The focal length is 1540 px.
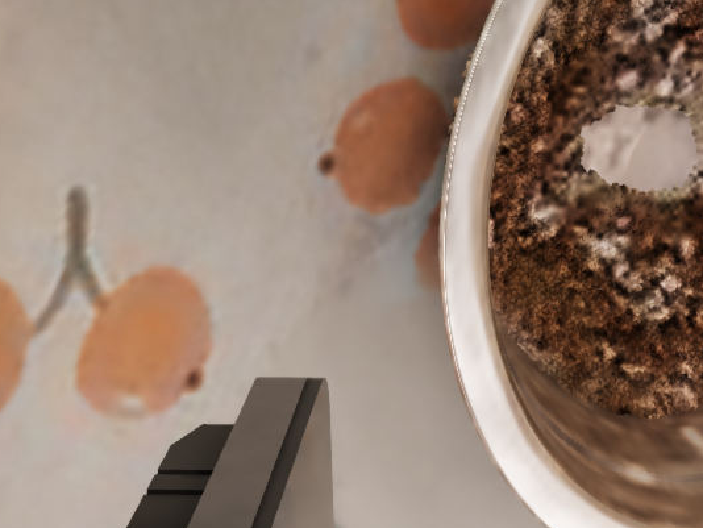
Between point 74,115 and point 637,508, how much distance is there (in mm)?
109

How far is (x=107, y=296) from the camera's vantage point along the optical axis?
0.797 feet

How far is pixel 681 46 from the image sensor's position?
0.911 feet

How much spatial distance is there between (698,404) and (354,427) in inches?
2.54

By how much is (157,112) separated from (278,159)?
0.073 ft

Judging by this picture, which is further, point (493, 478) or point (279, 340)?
point (493, 478)

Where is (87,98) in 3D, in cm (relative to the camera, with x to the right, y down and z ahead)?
(-3.9, -2.5, 23.4)

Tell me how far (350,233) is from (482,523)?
6.7cm

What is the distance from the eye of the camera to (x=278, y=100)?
0.816 ft

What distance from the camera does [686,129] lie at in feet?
0.942

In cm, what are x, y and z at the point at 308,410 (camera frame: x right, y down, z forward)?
(-0.4, 1.4, 14.3)

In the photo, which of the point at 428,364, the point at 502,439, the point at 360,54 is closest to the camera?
the point at 502,439

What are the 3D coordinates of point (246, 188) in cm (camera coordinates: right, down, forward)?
(-1.7, -1.2, 25.0)

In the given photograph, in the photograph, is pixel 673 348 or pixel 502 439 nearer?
pixel 502 439

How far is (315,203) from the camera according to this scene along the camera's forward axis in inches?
10.08

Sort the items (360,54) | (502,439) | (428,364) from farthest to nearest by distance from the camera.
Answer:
(428,364)
(360,54)
(502,439)

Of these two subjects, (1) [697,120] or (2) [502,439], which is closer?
(2) [502,439]

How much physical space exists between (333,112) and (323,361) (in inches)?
1.69

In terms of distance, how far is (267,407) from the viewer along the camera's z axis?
0.474 feet

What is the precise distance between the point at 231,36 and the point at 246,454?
0.394ft

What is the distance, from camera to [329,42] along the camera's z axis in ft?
0.822

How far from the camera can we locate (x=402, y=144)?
0.857 feet

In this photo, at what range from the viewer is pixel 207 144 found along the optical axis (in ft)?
0.803
